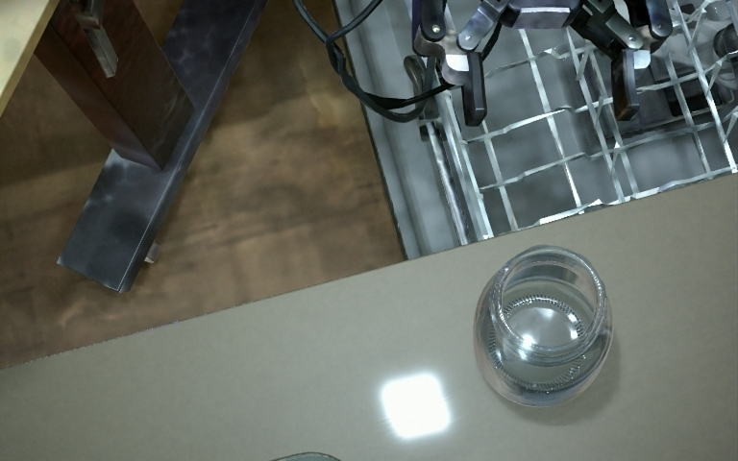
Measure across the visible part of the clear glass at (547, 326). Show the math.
Physical span ≈ 7.5 cm
Endpoints: (472, 326), (614, 326)
Span in pixels = 614 - 472 = 142 px
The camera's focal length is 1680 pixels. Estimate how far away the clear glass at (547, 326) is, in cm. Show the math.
Depth = focal length * physical span / span in pixels = 1680 * 7.5 / 142 = 88.7 cm
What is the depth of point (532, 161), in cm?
176.9
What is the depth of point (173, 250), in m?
1.96
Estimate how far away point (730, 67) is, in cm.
137.2
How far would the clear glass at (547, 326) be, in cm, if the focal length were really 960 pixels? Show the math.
Depth = focal length * physical span / span in pixels = 960 * 7.5 / 142 = 50.7 cm
